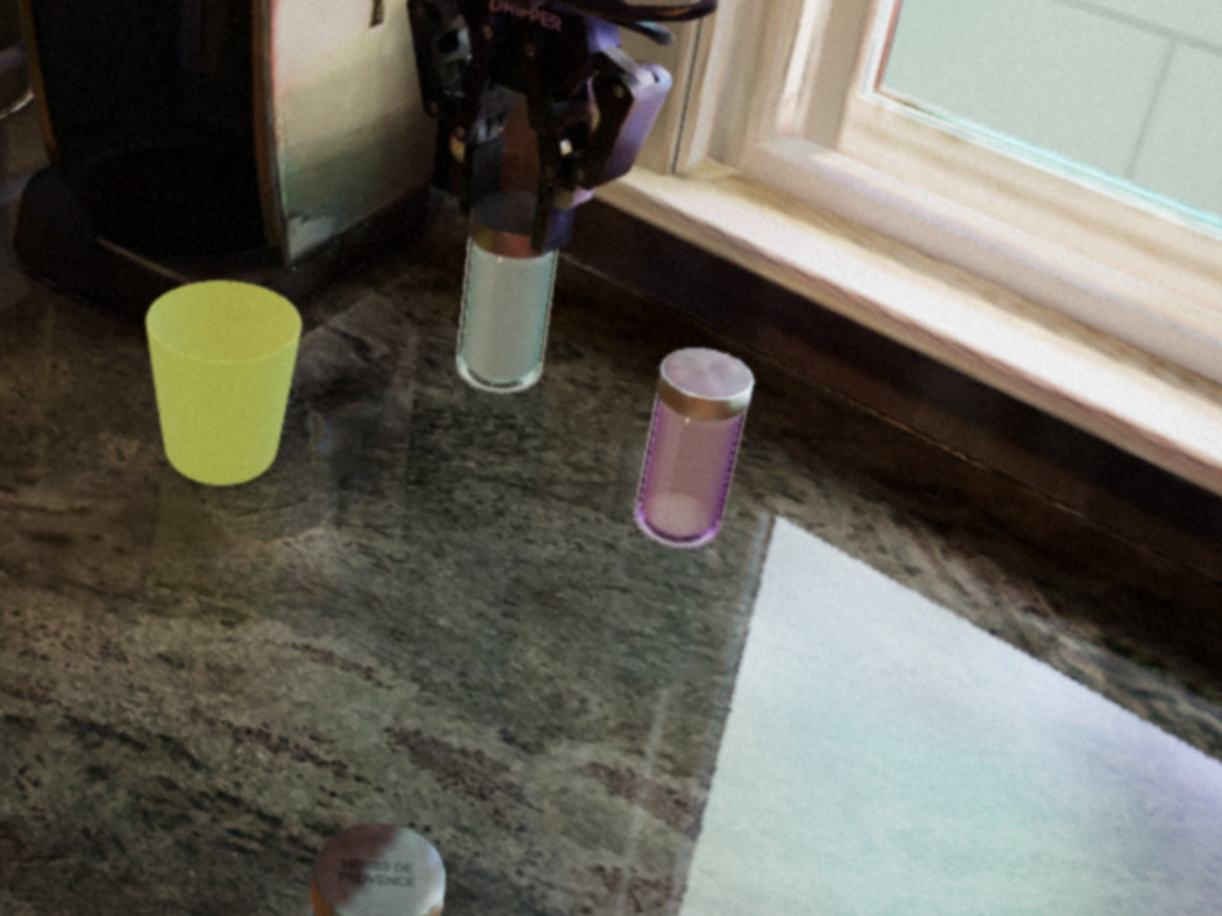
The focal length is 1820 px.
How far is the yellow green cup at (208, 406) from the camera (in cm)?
92.8
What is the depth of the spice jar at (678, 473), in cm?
87.9
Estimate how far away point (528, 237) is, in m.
0.85
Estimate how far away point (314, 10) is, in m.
0.96
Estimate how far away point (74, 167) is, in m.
1.14
